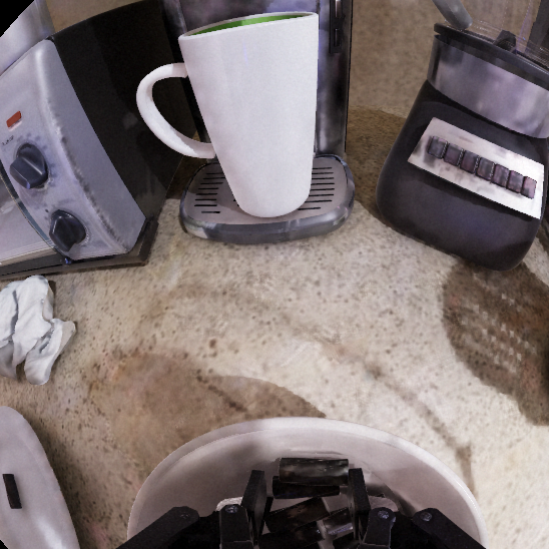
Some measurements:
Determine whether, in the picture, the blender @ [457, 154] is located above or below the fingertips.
In the picture, the blender @ [457, 154] is above the fingertips.
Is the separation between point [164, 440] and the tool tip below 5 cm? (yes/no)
no
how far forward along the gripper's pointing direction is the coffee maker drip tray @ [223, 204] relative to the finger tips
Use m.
Close to 0.086 m.
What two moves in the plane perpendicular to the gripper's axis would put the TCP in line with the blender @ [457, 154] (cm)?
You'd move 10.6 cm right and 20.7 cm up.
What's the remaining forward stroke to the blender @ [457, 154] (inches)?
0.7 in in the pointing direction.
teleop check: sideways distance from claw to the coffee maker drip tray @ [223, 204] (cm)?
That's 7.6 cm left.
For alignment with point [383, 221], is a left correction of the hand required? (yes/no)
no
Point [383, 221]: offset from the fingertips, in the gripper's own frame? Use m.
Shift 0.067 m right, 0.178 m up and 0.099 m forward.
